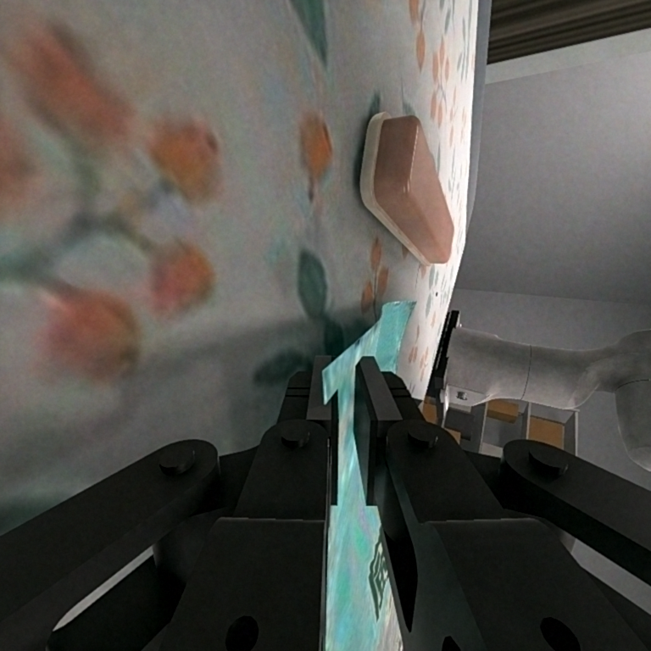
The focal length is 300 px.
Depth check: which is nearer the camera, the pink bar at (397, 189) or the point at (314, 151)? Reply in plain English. The point at (314, 151) is in front.
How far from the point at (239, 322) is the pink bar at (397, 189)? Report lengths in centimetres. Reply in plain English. Approximately 10.8 cm.
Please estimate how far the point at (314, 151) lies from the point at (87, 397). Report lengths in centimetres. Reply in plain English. About 11.1 cm.
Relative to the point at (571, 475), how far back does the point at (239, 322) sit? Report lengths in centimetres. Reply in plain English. The point at (239, 322) is 5.2 cm farther back.
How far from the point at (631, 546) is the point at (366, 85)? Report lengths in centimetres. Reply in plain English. I get 18.5 cm.
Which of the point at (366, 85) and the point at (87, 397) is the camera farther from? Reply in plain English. I think the point at (366, 85).
